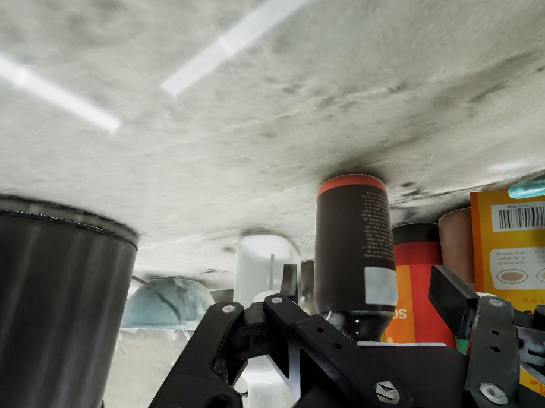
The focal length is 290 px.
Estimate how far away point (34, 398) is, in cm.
21.4
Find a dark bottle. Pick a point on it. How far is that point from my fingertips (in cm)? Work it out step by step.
Where the fingertips would meet: pixel (360, 274), depth ≈ 17.0 cm
Dark bottle: pixel (342, 300), depth ≈ 16.3 cm
Forward = object depth - fingertip depth = 16.3 - 17.0 = -0.7 cm
Right of the fingertips ≈ -1.1 cm
Down from the fingertips ≈ 1.4 cm
Straight-line distance = √(forward² + right² + down²) = √((-0.7)² + (-1.1)² + 1.4²) = 1.9 cm
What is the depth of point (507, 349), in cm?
8.3
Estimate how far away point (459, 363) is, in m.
0.09
